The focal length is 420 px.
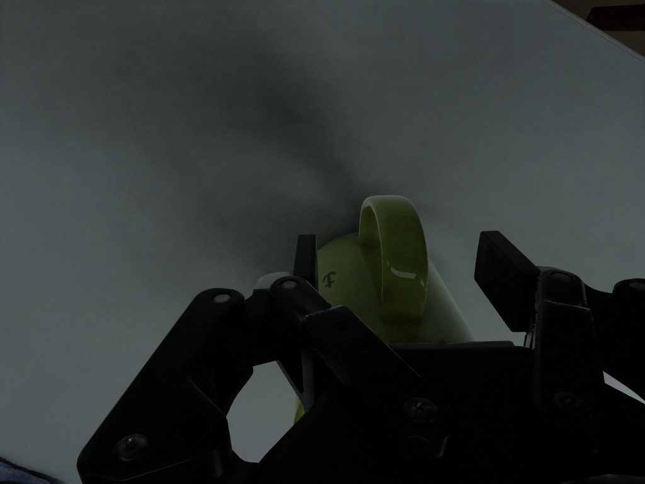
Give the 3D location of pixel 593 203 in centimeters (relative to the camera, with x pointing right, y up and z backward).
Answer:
(14.9, 2.1, -23.0)

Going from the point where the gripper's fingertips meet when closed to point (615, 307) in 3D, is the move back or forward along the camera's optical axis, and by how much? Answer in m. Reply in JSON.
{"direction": "back", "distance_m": 0.056}

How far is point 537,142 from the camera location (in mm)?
213

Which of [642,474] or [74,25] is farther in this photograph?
[74,25]

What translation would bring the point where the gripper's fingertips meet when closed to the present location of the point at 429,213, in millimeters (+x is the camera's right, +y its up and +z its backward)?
(29, 18, -58)

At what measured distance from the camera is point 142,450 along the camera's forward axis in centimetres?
7.0

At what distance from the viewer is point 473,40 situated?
0.190 m

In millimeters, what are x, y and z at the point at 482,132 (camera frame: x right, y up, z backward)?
(80, 55, -209)

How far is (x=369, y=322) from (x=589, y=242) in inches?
6.37

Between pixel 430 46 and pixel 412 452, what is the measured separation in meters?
0.177

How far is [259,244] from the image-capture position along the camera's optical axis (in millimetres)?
232

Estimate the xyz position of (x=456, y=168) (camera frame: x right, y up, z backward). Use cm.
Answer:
(7.0, 3.8, -21.7)

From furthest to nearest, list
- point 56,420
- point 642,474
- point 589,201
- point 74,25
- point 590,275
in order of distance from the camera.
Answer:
point 56,420 > point 590,275 > point 589,201 > point 74,25 > point 642,474

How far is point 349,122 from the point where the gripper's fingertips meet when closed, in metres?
0.071

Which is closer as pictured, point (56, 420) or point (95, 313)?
point (95, 313)

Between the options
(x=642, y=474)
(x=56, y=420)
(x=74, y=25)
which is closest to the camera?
(x=642, y=474)

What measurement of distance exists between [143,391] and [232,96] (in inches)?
5.91

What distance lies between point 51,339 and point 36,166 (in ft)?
0.367

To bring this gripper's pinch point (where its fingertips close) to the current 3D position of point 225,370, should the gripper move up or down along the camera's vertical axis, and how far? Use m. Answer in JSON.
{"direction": "down", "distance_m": 0.033}

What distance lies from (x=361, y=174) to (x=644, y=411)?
15.9 centimetres

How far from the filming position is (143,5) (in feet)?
0.583

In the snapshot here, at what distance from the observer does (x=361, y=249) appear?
0.693 ft

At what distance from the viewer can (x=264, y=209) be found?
223 mm

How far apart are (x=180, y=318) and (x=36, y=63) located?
0.515 feet

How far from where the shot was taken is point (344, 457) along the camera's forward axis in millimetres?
70

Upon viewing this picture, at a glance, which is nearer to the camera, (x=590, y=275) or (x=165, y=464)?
(x=165, y=464)

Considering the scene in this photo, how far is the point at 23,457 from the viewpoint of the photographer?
30.3 centimetres
